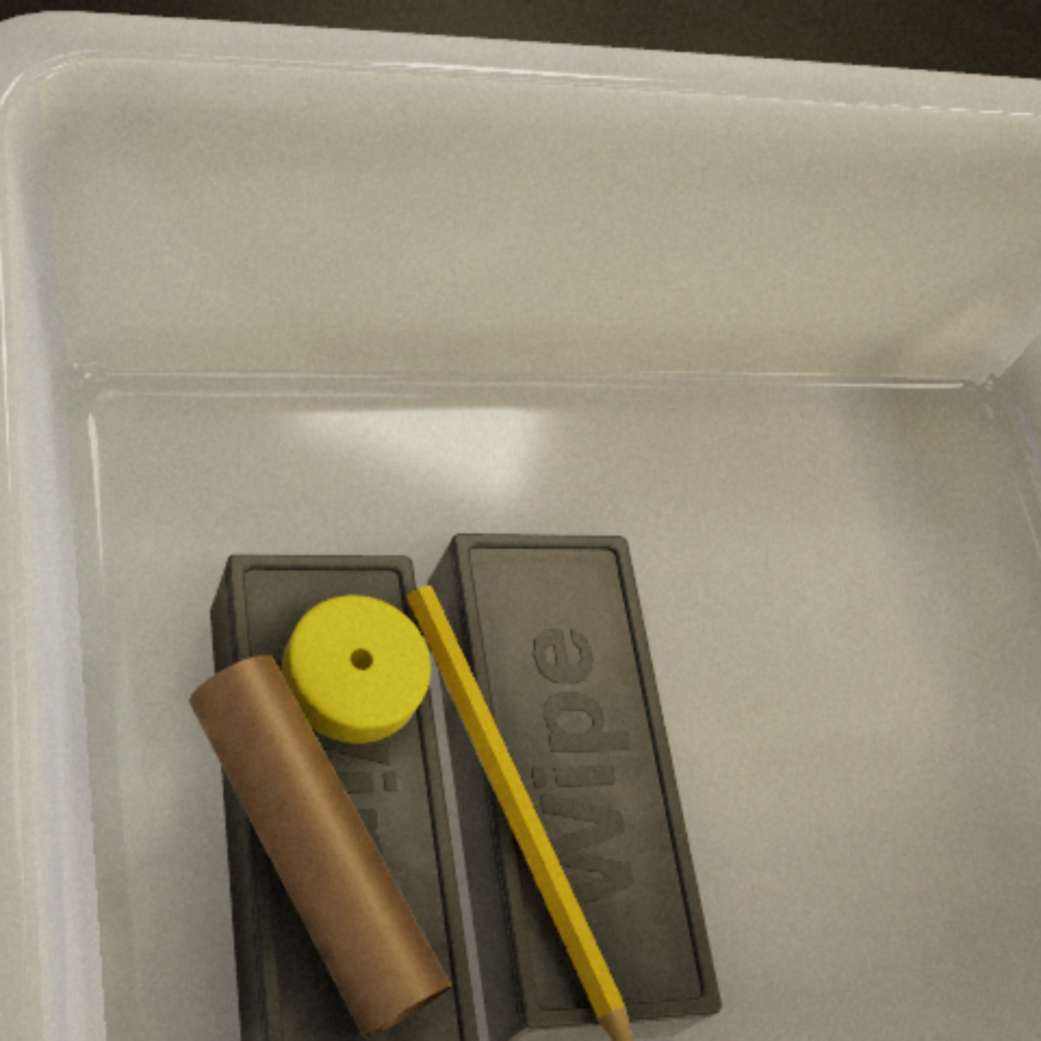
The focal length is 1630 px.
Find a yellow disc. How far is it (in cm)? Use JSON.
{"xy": [345, 673], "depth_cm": 37.4}
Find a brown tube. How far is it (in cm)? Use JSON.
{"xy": [270, 744], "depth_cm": 35.0}
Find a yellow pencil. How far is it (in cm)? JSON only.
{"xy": [499, 762], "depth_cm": 38.0}
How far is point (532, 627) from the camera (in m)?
0.409
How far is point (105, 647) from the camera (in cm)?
40.5
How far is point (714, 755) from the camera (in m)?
0.438
